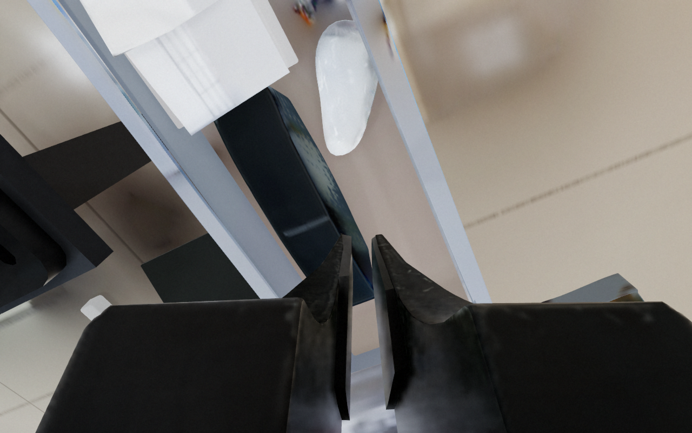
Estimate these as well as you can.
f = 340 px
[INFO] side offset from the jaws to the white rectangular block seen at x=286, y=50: left: 3 cm
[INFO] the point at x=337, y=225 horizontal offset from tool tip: left: 1 cm
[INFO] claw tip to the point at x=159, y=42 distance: 11 cm
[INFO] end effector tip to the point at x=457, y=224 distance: 7 cm
